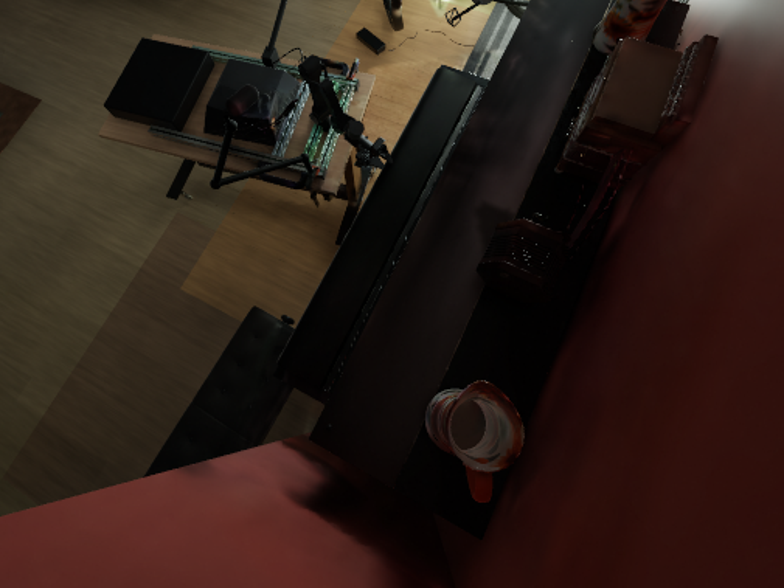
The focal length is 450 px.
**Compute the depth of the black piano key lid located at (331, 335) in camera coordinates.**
158.4 cm

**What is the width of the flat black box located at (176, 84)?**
37.7 cm

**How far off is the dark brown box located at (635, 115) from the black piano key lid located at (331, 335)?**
109.1 cm

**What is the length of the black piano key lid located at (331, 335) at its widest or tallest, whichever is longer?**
135.8 cm

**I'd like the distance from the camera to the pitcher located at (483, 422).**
100.2 cm

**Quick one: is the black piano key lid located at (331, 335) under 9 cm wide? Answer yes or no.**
no

